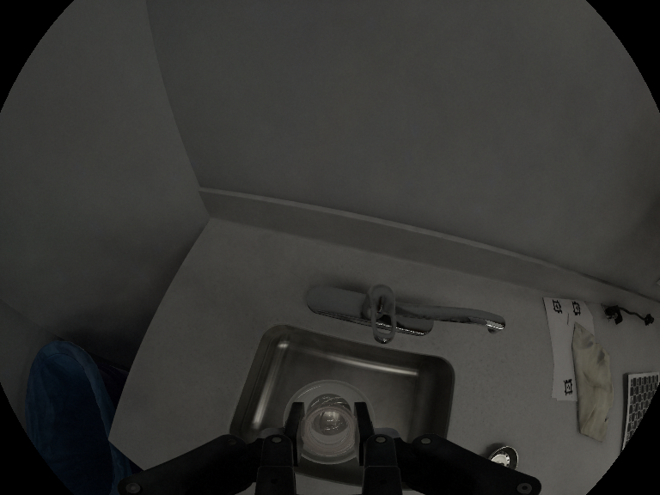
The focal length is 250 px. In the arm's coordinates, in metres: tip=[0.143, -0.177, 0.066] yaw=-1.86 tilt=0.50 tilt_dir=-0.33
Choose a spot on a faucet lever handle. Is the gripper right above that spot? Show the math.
Faucet lever handle: pixel (381, 298)
Where the gripper would land: (327, 411)
Gap right in the image ~ 0.084 m
Gap up in the image ~ 0.163 m
Image right, in the arm's axes = (cos(yaw), sin(yaw)) = (cos(-1.86), sin(-1.86)) = (-0.285, -0.958)
Image up, in the arm's axes = (-sin(yaw), cos(yaw)) = (0.958, -0.285)
Move = gap right * image right + gap up * image up = 0.084 * (-0.285, -0.958) + 0.163 * (0.958, -0.285) = (0.132, -0.127) m
Target = tip + move = (0.143, -0.177) + (0.132, -0.127) = (0.275, -0.304) m
Length of the move = sqrt(0.132**2 + (-0.127)**2) = 0.183 m
Lined up (within 0.02 m)? 0.183 >= 0.02, so no
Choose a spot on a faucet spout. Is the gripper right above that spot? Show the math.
Faucet spout: pixel (443, 315)
Where the gripper would land: (327, 411)
Gap right in the image ~ 0.182 m
Gap up in the image ~ 0.126 m
Image right, in the arm's axes = (cos(yaw), sin(yaw)) = (cos(-1.86), sin(-1.86)) = (-0.285, -0.958)
Image up, in the arm's axes = (-sin(yaw), cos(yaw)) = (0.958, -0.285)
Move = gap right * image right + gap up * image up = 0.182 * (-0.285, -0.958) + 0.126 * (0.958, -0.285) = (0.069, -0.210) m
Target = tip + move = (0.143, -0.177) + (0.069, -0.210) = (0.212, -0.387) m
Length of the move = sqrt(0.069**2 + (-0.210)**2) = 0.221 m
Lined up (within 0.02 m)? 0.221 >= 0.02, so no
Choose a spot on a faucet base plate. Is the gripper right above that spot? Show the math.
Faucet base plate: pixel (335, 305)
Where the gripper would land: (327, 411)
Gap right in the image ~ 0.017 m
Gap up in the image ~ 0.188 m
Image right, in the arm's axes = (cos(yaw), sin(yaw)) = (cos(-1.86), sin(-1.86)) = (-0.285, -0.958)
Image up, in the arm's axes = (-sin(yaw), cos(yaw)) = (0.958, -0.285)
Move = gap right * image right + gap up * image up = 0.017 * (-0.285, -0.958) + 0.188 * (0.958, -0.285) = (0.175, -0.070) m
Target = tip + move = (0.143, -0.177) + (0.175, -0.070) = (0.318, -0.247) m
Length of the move = sqrt(0.175**2 + (-0.070)**2) = 0.188 m
Lined up (within 0.02 m)? 0.188 >= 0.02, so no
